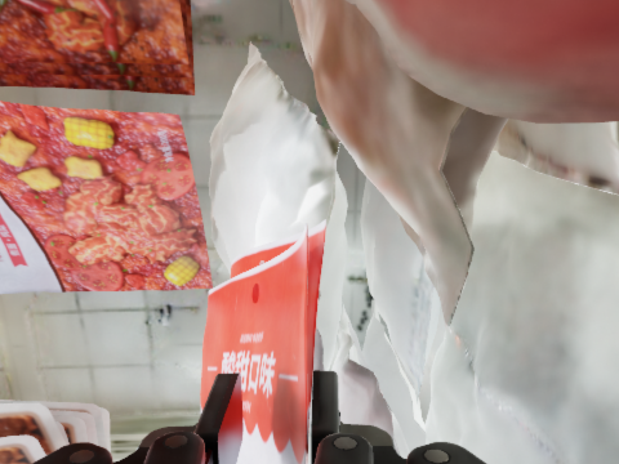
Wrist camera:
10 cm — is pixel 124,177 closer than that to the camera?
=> No.
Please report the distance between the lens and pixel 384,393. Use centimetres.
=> Around 37.3 cm.
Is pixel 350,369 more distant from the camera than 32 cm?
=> No.
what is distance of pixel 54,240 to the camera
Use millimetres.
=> Around 342 mm.
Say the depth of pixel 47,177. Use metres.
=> Around 0.303 m.
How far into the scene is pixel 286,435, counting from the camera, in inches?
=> Around 5.9 in.
